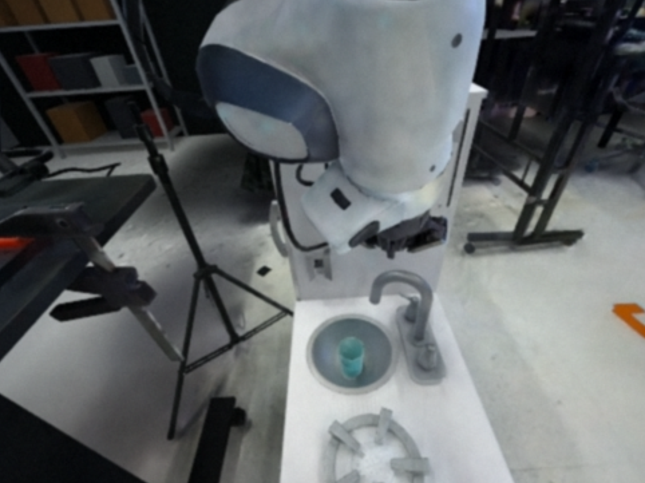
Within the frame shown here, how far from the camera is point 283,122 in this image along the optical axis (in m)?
0.185

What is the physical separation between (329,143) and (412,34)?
80 millimetres

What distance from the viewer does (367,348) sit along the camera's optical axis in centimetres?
58.5

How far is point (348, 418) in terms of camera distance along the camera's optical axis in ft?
1.438

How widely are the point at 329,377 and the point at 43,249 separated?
44.3 cm

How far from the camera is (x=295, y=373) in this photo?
1.654 ft

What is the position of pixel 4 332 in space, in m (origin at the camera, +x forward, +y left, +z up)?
(0.229, 0.234, -0.069)

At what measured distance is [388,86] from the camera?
0.147 metres

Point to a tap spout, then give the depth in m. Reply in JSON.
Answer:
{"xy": [422, 285], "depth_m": 0.440}

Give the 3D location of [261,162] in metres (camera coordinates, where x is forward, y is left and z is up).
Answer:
(1.956, 0.376, 0.489)

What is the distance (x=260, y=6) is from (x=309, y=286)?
499 millimetres

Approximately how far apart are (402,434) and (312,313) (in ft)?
0.892

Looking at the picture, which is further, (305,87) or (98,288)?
(98,288)

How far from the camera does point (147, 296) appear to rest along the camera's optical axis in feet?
1.114

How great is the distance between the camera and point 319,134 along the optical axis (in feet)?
0.618

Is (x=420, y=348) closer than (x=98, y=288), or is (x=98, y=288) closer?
(x=98, y=288)

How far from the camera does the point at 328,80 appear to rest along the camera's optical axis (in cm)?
16.3

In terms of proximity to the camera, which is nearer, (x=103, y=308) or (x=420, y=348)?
(x=103, y=308)

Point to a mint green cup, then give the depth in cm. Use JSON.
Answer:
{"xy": [351, 363], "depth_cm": 51.5}

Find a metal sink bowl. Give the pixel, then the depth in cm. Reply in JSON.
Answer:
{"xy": [323, 352], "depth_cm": 57.2}
